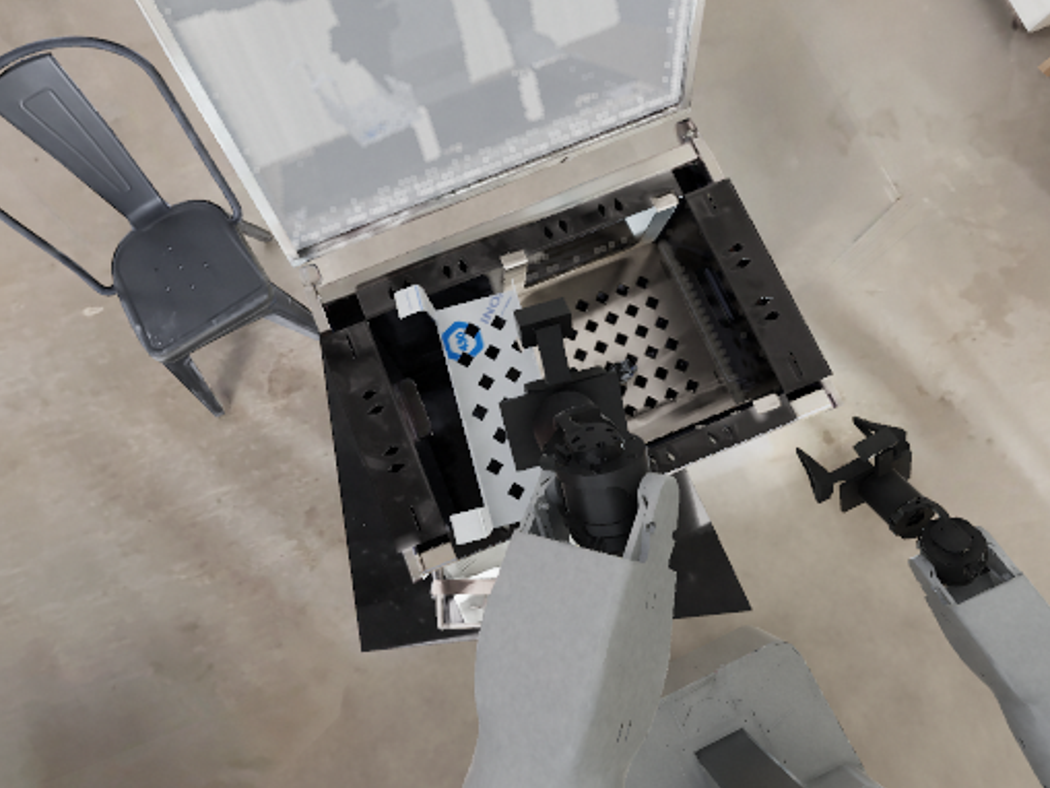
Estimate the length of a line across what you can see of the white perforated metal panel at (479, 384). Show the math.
Physical size ≈ 22.9 cm
Edges: (459, 305), (514, 521)
Apparent size = √((514 - 459)² + (521 - 305)²) = 223 px
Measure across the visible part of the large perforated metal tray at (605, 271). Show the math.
Physical size ≈ 24.1 cm
Edges: (596, 260), (664, 434)
Apparent size = √((664 - 596)² + (434 - 260)²) = 187 px
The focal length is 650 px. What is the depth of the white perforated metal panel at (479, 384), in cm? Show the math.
Depth = focal length × physical size / apparent size = 650 × 22.9 / 223 = 66.7 cm
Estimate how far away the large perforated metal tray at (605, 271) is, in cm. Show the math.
Depth = focal length × physical size / apparent size = 650 × 24.1 / 187 = 83.8 cm
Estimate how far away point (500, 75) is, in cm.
67.3
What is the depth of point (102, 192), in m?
1.434
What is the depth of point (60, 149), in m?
1.337
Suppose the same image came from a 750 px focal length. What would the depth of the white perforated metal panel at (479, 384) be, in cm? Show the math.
Depth = focal length × physical size / apparent size = 750 × 22.9 / 223 = 77.0 cm
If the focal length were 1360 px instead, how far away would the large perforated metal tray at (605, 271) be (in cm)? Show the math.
Depth = focal length × physical size / apparent size = 1360 × 24.1 / 187 = 175.3 cm
